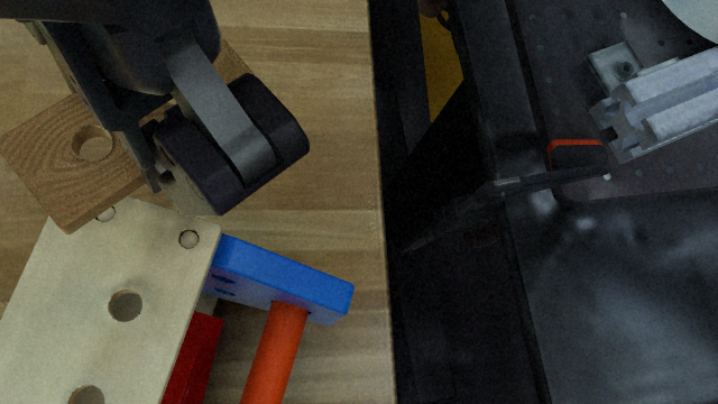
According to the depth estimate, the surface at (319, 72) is 450 mm from the camera.
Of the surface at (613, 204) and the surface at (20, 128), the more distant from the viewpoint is the surface at (613, 204).
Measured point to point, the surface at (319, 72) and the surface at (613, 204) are 229 mm apart.
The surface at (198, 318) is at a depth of 376 mm.
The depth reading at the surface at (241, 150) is 138 mm.
